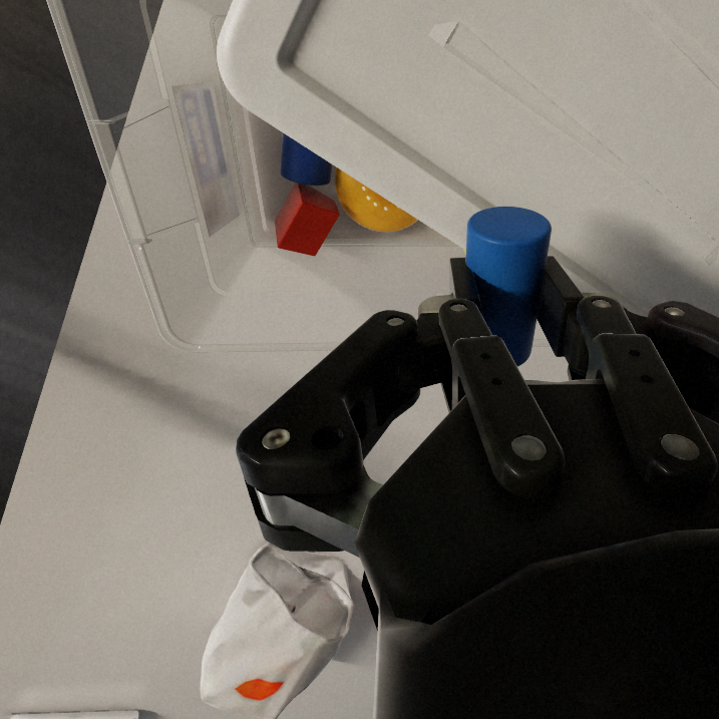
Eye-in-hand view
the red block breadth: 42 mm
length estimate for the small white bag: 246 mm
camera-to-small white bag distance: 550 mm
